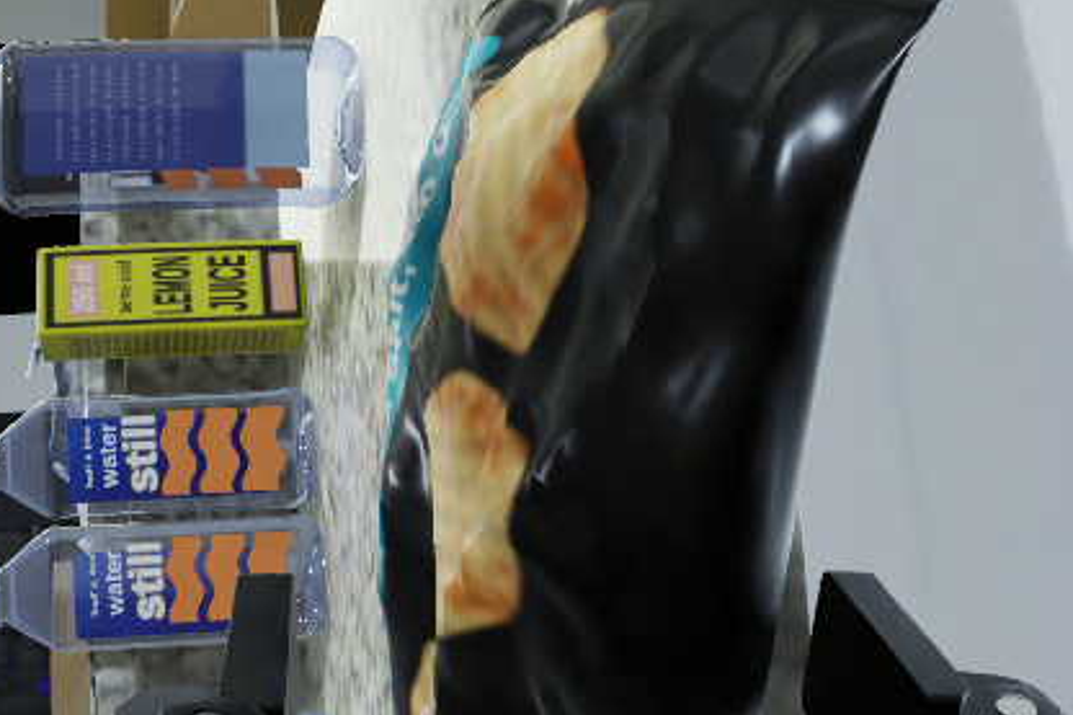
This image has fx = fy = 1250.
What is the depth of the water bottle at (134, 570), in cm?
60.0
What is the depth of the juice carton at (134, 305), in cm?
62.7
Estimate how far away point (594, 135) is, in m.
0.136
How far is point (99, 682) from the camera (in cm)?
63.3
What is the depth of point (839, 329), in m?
0.345
